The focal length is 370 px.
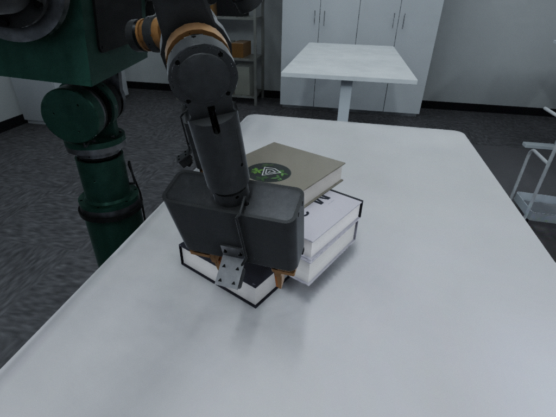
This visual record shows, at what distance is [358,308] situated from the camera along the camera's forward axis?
56.8 centimetres

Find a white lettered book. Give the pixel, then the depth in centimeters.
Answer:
(321, 232), 52.6 centimeters

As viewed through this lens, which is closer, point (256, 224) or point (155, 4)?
point (155, 4)

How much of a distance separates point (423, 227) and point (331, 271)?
0.256m

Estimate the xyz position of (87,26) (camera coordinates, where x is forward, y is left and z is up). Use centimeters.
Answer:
(56.8, 29.4, 28.1)

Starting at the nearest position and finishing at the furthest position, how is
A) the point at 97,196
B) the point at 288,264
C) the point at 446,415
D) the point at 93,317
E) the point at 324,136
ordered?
the point at 288,264 → the point at 446,415 → the point at 93,317 → the point at 97,196 → the point at 324,136

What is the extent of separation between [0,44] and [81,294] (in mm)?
407

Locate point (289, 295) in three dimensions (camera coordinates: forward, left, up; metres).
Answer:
(0.588, -0.019, -0.140)

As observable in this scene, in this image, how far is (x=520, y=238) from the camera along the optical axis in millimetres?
744

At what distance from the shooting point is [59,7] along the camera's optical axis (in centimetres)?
50.8

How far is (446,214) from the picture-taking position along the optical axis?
2.679 ft

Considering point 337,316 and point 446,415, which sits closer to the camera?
point 446,415

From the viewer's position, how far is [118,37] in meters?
0.680

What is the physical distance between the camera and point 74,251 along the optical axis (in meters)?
1.822

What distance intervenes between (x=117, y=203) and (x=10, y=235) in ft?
4.927

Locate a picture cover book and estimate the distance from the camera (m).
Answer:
[308,273], 0.538 m

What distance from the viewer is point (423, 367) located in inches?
18.88

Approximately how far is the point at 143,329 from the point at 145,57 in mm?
635

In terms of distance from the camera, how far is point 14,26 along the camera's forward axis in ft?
1.676
